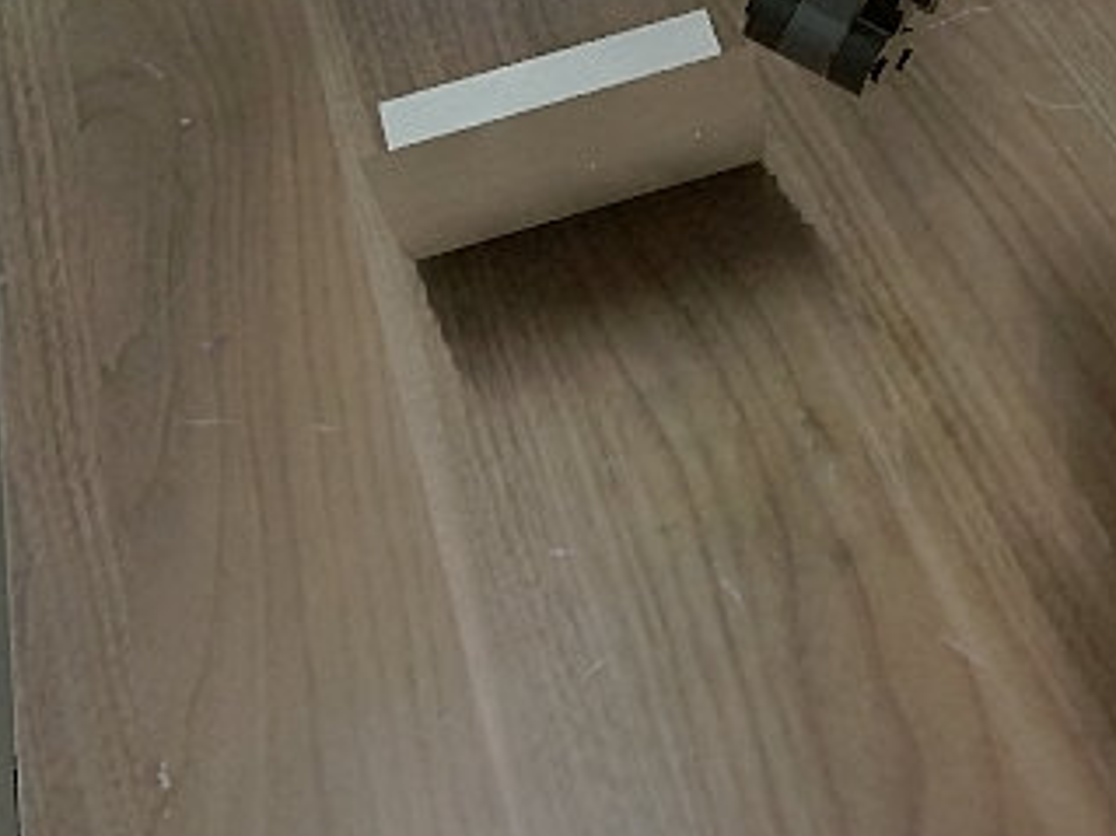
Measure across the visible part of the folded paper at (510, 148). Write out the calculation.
Physical span: about 10.1 cm
Endpoints: (371, 189), (758, 76)
Apparent span = sqrt((758 - 371)^2 + (189 - 76)^2) = 403 px
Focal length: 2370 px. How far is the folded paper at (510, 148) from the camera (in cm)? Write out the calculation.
Distance = focal length * physical span / apparent span = 2370 * 10.1 / 403 = 59.4 cm
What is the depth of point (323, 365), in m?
0.64
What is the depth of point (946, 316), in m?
0.60
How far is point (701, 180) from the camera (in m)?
0.66
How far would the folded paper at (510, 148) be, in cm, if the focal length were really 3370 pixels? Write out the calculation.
Distance = focal length * physical span / apparent span = 3370 * 10.1 / 403 = 84.5 cm
